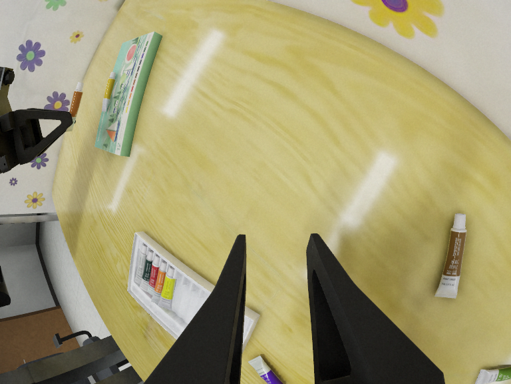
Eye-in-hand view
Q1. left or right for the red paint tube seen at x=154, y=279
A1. left

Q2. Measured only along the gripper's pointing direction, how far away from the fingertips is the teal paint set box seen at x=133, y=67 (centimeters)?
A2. 26.9 cm

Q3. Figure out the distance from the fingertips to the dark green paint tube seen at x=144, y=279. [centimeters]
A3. 24.0 cm

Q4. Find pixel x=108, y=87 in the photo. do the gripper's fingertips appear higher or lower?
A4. lower

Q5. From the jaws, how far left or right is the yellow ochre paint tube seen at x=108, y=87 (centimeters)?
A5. left: 23.7 cm

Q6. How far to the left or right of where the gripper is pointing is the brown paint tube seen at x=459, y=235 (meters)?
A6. right: 0.129 m

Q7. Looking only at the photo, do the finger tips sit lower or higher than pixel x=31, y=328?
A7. higher

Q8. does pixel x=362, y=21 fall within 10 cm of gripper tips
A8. no

